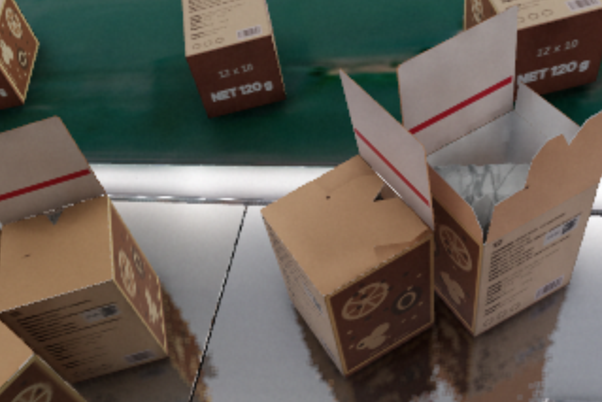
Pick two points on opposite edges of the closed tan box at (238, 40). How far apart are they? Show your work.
Real span ≈ 7.5 cm
Edges: (185, 54), (273, 32)
Apparent span = √((273 − 185)² + (54 − 32)²) = 91 px
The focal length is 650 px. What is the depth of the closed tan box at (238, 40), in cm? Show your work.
Depth = focal length × real span ÷ apparent span = 650 × 7.5 ÷ 91 = 53.6 cm
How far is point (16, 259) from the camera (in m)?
0.406
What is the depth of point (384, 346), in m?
0.417
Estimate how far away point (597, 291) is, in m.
0.420
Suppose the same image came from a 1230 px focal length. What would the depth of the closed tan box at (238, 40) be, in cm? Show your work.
Depth = focal length × real span ÷ apparent span = 1230 × 7.5 ÷ 91 = 101.4 cm
